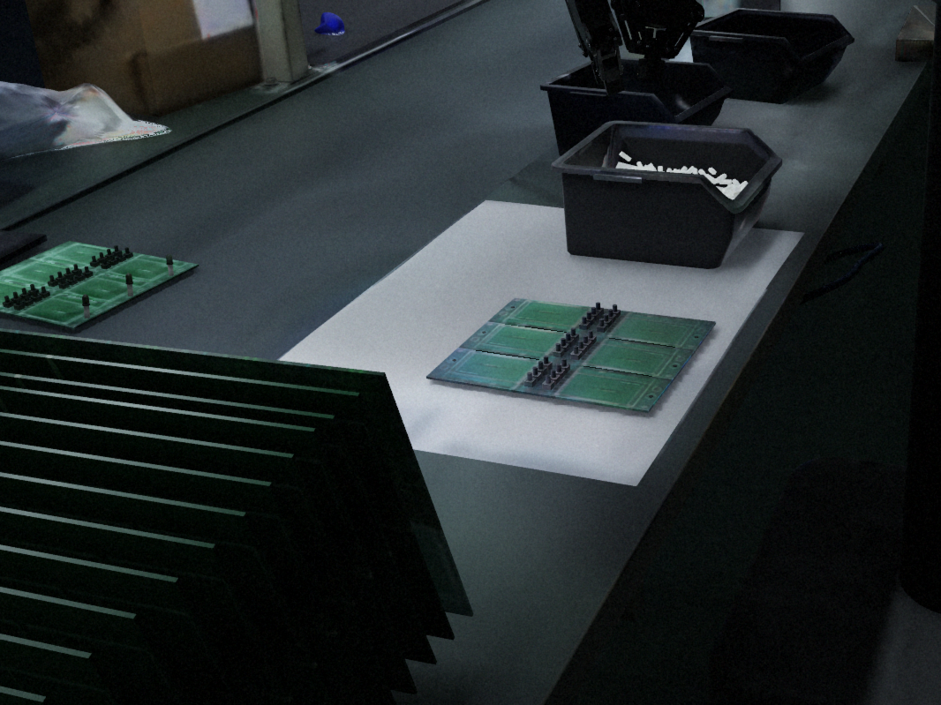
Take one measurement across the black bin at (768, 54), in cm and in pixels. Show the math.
Actual span ≈ 16.7 cm
Edges: (691, 51), (840, 61)
Span in the image = √((840 − 691)² + (61 − 51)²) = 149 px
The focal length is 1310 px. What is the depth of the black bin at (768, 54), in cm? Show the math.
Depth = focal length × actual span / span in the image = 1310 × 16.7 / 149 = 146.8 cm
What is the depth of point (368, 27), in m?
1.907
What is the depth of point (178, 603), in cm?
37.5
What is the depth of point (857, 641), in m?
1.338
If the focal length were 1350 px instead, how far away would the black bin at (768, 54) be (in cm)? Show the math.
Depth = focal length × actual span / span in the image = 1350 × 16.7 / 149 = 151.3 cm
